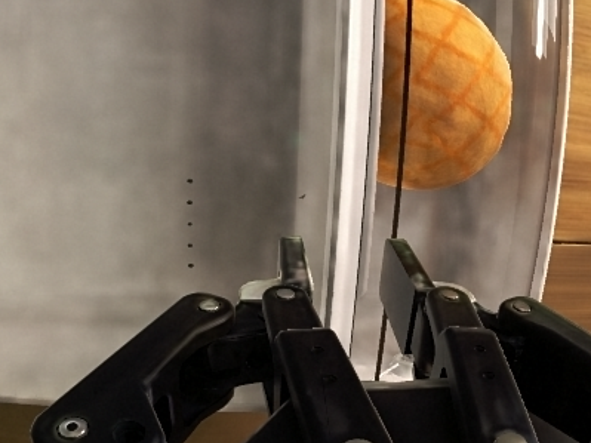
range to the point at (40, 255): 31.0 cm
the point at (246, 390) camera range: 26.1 cm
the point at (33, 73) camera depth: 28.5 cm
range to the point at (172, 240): 31.7 cm
